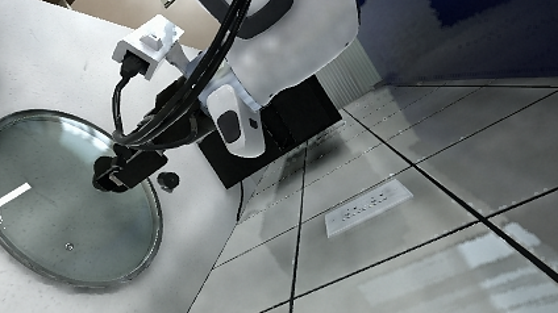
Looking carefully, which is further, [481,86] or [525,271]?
[481,86]

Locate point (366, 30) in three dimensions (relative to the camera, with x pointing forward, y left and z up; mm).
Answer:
(1337, -323, 506)

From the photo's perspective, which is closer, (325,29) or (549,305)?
(549,305)

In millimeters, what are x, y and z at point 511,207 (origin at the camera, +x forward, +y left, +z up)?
(301, -197, -47)

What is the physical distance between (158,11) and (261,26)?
1.880 meters

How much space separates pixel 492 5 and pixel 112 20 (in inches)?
80.11

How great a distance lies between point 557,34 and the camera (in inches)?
18.18

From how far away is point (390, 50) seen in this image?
3.915 ft

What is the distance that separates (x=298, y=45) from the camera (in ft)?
0.962

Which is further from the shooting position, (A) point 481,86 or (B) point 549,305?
(A) point 481,86

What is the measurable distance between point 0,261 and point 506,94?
2.396 feet

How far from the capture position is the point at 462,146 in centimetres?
46.6

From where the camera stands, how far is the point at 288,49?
0.964 ft

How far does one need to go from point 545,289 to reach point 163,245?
1.533 ft

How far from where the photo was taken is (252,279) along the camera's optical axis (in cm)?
43.9

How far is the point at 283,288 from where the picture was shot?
0.369m

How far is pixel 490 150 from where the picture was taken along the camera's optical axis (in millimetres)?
414

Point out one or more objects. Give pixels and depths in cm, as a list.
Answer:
- glass pan lid (61, 158): 35.5 cm
